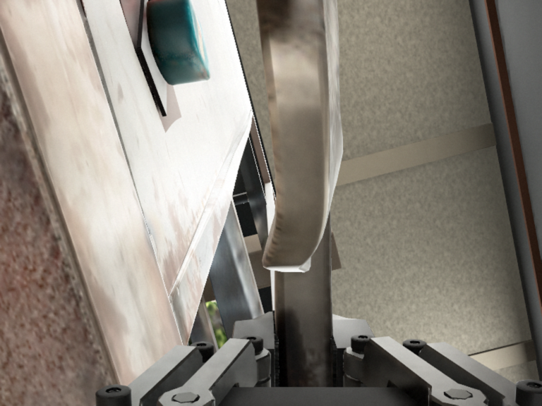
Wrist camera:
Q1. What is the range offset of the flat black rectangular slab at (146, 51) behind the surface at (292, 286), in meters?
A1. 0.225

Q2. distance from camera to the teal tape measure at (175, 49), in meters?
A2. 0.419

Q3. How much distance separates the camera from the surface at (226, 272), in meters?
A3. 1.228

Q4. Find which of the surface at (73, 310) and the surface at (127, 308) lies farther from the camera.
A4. surface at (127, 308)

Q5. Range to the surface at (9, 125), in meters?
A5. 0.194

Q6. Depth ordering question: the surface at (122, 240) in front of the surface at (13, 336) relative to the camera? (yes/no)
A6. No.

